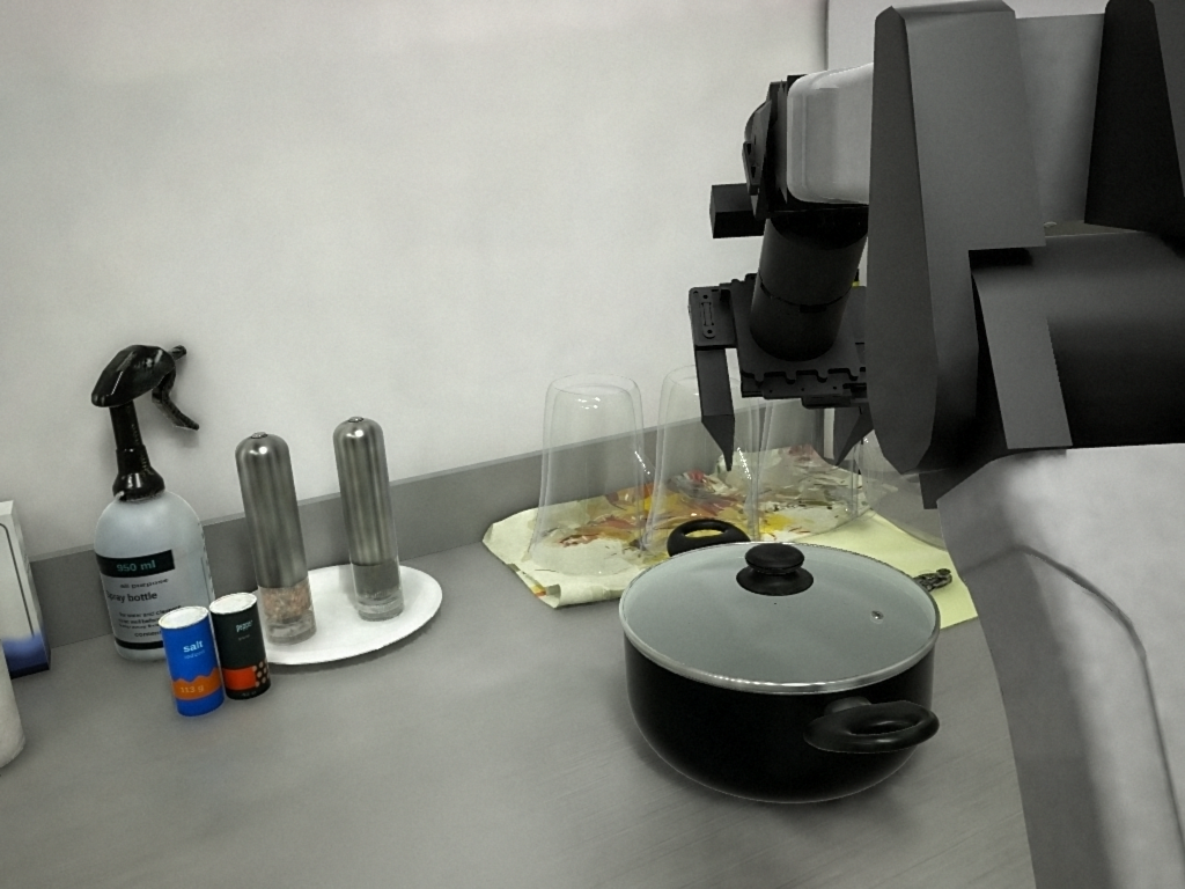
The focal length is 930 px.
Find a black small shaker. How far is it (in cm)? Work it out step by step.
Pixel: (248, 639)
Edge pixels: (231, 594), (249, 699)
Apparent size = sqrt((249 - 231)^2 + (699 - 594)^2) = 107 px
Real size ≈ 9.7 cm
Distance = focal length * real size / apparent size = 930 * 9.7 / 107 = 84.3 cm
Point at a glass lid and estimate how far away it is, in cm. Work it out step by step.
Pixel: (723, 589)
Edge pixels: (619, 617), (940, 617)
Apparent size = 940 - 619 = 321 px
Real size ≈ 24.1 cm
Distance = focal length * real size / apparent size = 930 * 24.1 / 321 = 69.8 cm
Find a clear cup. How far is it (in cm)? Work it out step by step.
Pixel: (601, 486)
Edge pixels: (594, 575), (616, 375)
Apparent size = sqrt((616 - 594)^2 + (575 - 375)^2) = 201 px
Real size ≈ 22.8 cm
Distance = focal length * real size / apparent size = 930 * 22.8 / 201 = 105.5 cm
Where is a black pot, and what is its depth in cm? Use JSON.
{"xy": [790, 746], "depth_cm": 63.5}
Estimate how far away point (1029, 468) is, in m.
0.22
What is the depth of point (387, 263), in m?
1.07
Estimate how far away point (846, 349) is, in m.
0.59
